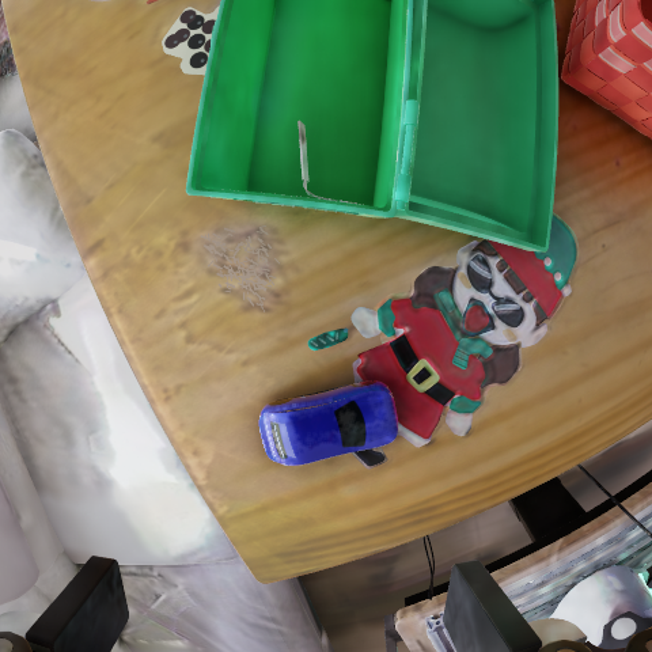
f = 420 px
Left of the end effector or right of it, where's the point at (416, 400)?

right

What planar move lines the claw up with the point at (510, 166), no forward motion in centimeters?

right: 10.5 centimeters and up: 14.5 centimeters

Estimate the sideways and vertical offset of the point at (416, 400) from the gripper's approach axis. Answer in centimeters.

right: 6.5 centimeters and up: 3.0 centimeters

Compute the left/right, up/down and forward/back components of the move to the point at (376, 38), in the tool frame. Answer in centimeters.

right: 4.5 centimeters, up: 21.7 centimeters and forward: 8.1 centimeters

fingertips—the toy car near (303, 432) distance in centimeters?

9.5 centimeters

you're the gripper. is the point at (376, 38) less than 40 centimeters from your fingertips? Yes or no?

yes

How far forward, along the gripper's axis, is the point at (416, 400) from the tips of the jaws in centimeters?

10.6 centimeters

